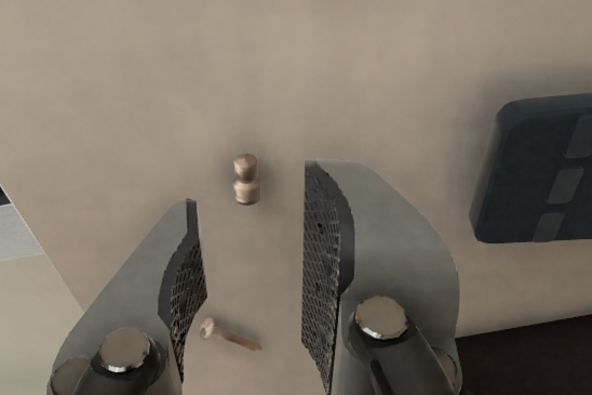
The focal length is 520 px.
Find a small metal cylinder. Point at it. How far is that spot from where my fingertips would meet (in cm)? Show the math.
Where the fingertips would meet: at (251, 205), depth ≈ 13.3 cm
Small metal cylinder: at (247, 194), depth ≈ 13.9 cm
Ahead = object depth − fingertip depth = 13.9 − 13.3 = 0.6 cm
Right of the fingertips ≈ -0.1 cm
Down from the fingertips ≈ -0.3 cm
Distance = √(ahead² + right² + down²) = √(0.6² + (-0.1)² + (-0.3)²) = 0.7 cm
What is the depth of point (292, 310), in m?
0.189
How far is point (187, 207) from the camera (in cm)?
11.9
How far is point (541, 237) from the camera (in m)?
0.132
